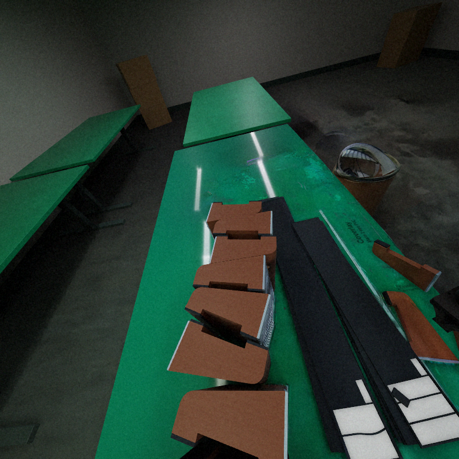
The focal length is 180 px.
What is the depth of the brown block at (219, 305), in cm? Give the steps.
Physical span ≈ 15.6 cm
Opposite edges: (189, 298), (265, 318)
Apparent span = √((265 − 189)² + (318 − 298)²) = 79 px
Depth = focal length × physical span ÷ apparent span = 180 × 15.6 ÷ 79 = 35.5 cm
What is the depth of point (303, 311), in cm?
50.1
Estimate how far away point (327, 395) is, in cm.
38.7
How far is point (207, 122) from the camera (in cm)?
170.5
